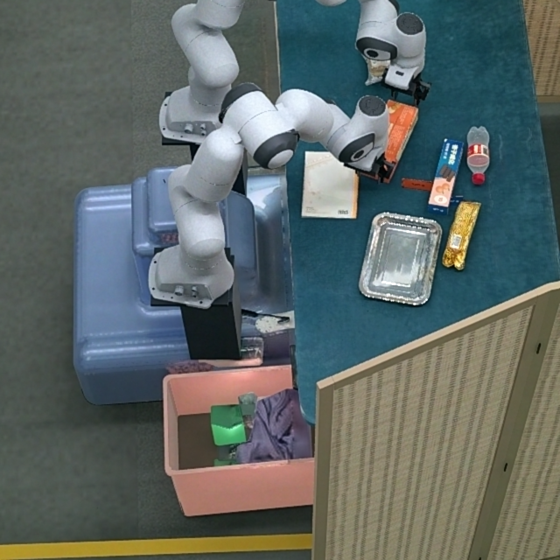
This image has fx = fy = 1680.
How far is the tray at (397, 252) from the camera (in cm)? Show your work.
Actual size ≈ 18.7 cm
Opposite edges: (365, 251), (435, 265)
Size in the image = √((435 - 365)² + (265 - 251)²) = 71 px
Depth = focal length × actual size / size in the image = 1680 × 18.7 / 71 = 442.5 cm
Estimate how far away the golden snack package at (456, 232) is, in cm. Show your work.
Actual size ≈ 5.6 cm
Opposite edges: (449, 231), (470, 236)
Size in the image = √((470 - 449)² + (236 - 231)²) = 22 px
Depth = focal length × actual size / size in the image = 1680 × 5.6 / 22 = 427.6 cm
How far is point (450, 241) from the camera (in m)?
4.39
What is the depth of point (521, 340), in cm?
344.2
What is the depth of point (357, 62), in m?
4.74
